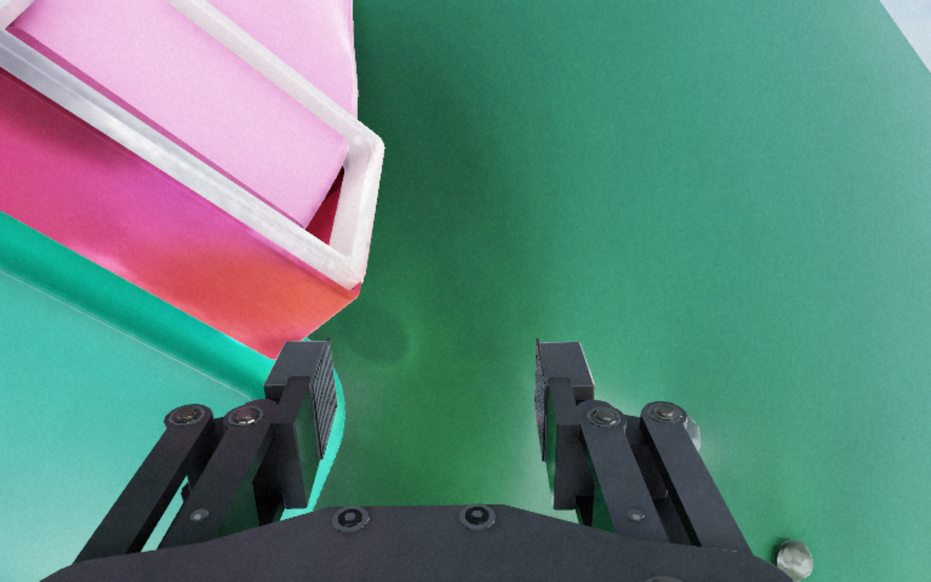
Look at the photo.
Input: Fingers closer to point (731,417) or the red box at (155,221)?
Output: Nearer: the red box
Input: What's the approach distance from the fingertips to point (612,38) (mm)?
Output: Roughly 318 mm.
Input: how far is point (612,38) off the gripper centerline, left or right (mm)?
Output: Roughly 92 mm right for point (612,38).
Input: How far am I from point (564,97), measured at the fingertips (mm)?
Output: Around 276 mm to point (564,97).
